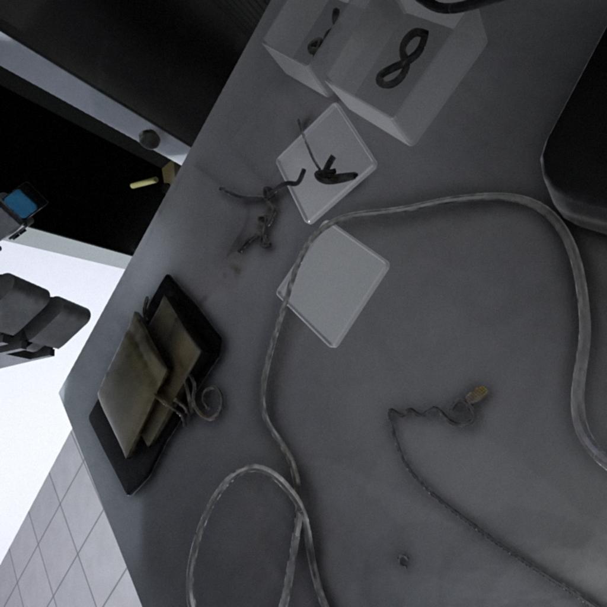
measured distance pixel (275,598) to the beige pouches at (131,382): 164 millimetres.
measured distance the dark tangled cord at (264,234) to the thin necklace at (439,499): 176 millimetres.
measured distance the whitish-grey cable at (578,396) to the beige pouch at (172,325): 232 millimetres.
